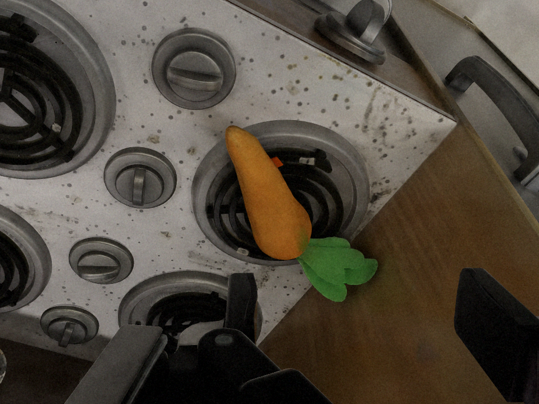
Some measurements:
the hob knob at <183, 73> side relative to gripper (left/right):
left
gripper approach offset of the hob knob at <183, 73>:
17.6 centimeters
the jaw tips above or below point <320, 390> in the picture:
above
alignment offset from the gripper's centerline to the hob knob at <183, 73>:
7.2 centimeters to the left, then 5.7 centimeters up
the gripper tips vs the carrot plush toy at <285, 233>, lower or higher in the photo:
lower
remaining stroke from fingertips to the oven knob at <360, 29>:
22.8 centimeters
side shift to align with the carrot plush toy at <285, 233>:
0.7 centimeters to the left
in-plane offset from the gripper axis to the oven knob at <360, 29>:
4.4 centimeters to the right, then 8.3 centimeters up
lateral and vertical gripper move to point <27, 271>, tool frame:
21.5 centimeters to the left, then 10.5 centimeters down
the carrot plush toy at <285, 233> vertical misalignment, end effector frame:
4.7 centimeters down
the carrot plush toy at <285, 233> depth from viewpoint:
35.1 centimeters
